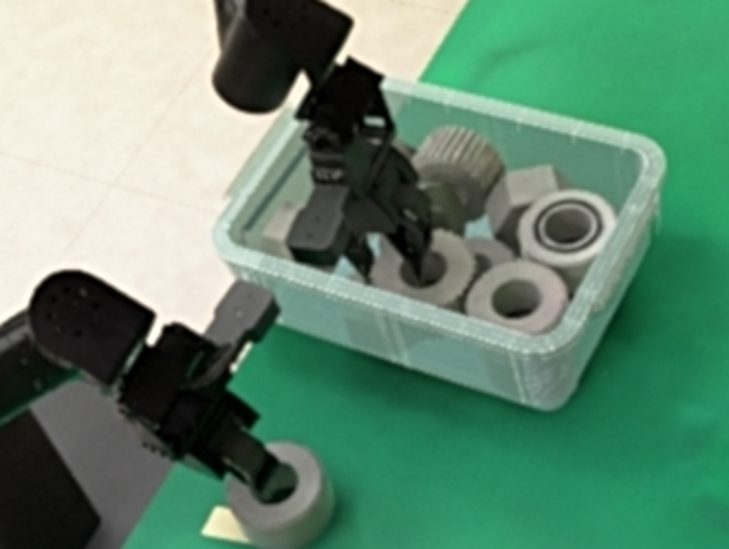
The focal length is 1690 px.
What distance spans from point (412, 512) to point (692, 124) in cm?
56.4

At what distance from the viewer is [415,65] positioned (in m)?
3.265

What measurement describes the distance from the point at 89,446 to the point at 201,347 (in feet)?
3.544

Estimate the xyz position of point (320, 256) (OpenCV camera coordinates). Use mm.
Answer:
(-40, -16, 1541)

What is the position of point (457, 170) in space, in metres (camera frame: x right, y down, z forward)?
(0.098, -0.110, 1.803)

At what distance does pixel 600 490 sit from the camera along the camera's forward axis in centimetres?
163.6

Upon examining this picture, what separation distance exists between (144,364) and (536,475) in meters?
0.422

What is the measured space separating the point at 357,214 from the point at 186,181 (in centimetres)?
160.5

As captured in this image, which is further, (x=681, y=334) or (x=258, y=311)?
(x=681, y=334)

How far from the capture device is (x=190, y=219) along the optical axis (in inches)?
123.48

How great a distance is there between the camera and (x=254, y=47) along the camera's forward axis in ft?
4.977

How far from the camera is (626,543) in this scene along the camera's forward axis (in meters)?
1.594

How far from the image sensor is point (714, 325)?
1.726 meters

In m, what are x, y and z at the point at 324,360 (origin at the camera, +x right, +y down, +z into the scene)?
(-0.042, 0.091, 1.801)

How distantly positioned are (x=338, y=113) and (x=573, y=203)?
0.309m

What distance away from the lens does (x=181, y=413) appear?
1558mm

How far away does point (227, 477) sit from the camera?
1.734m

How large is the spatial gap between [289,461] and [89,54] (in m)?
1.986

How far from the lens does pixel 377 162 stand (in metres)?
1.616
